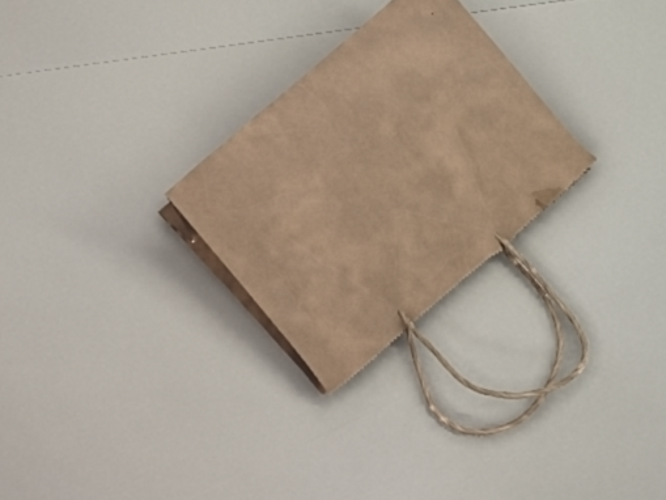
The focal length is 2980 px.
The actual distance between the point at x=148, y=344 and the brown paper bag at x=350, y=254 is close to 0.13 m.
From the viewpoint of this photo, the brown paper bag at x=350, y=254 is 1.70 m away.
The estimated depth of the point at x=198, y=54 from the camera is 1.78 m.
